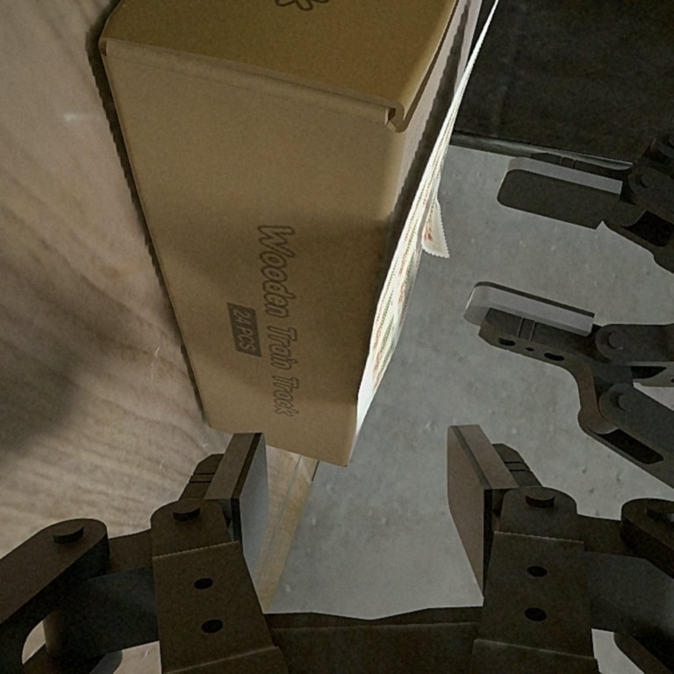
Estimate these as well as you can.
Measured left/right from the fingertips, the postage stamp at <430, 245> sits 0.03 metres to the right.
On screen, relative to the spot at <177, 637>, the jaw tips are higher.
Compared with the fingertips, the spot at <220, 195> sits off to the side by 0.03 metres to the left.
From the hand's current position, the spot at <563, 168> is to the right.
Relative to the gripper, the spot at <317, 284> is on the left.
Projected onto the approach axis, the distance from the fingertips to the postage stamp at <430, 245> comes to 0.09 metres.
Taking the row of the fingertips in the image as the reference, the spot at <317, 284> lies above it.
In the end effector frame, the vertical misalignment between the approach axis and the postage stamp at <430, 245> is 0.05 metres up.
